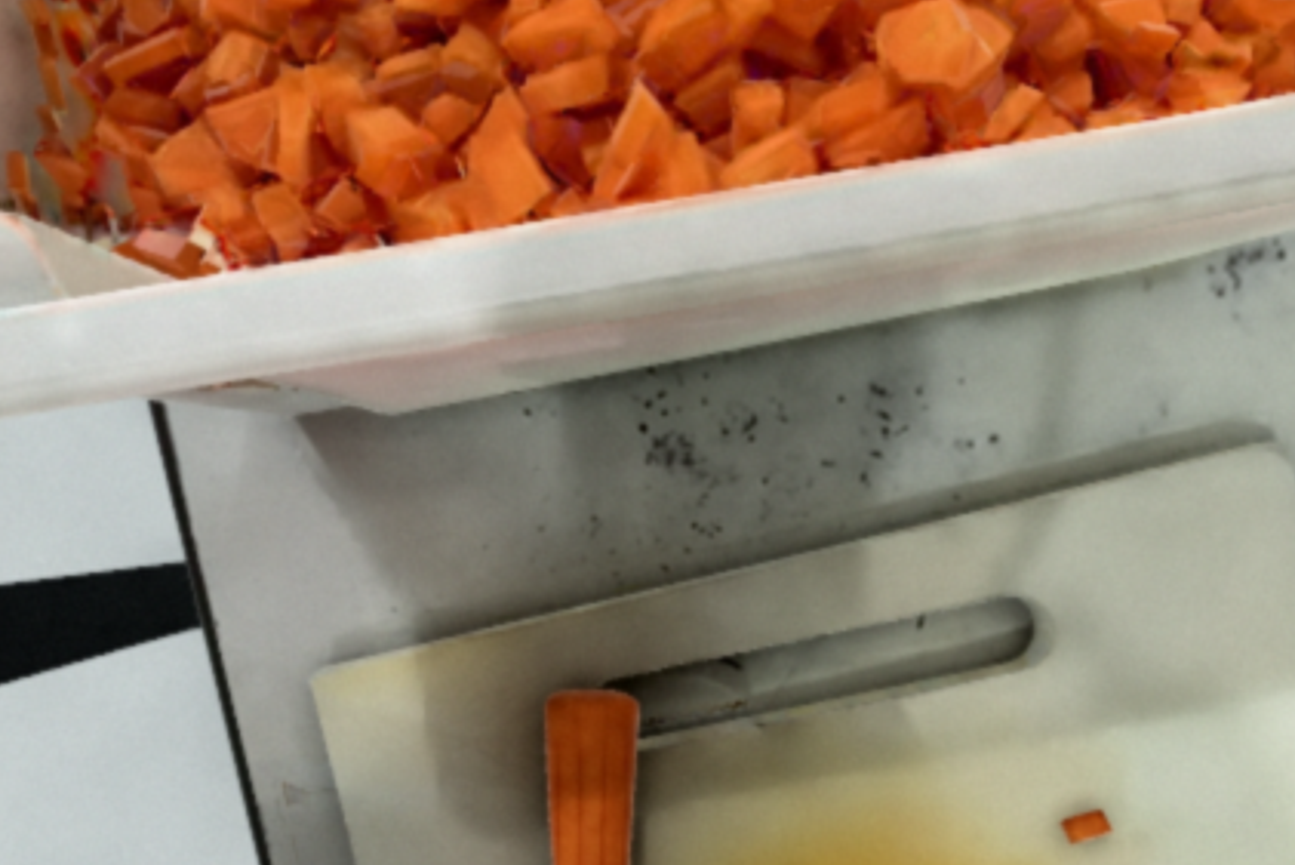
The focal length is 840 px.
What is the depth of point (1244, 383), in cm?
26.6
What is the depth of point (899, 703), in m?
0.26
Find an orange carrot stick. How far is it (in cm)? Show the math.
Pixel: (579, 761)
Endpoints: (550, 835), (629, 835)
Apparent size = 629 - 550 = 79 px
Real size ~ 2.3 cm
Distance = focal length * real size / apparent size = 840 * 2.3 / 79 = 24.5 cm
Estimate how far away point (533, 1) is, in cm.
15.1
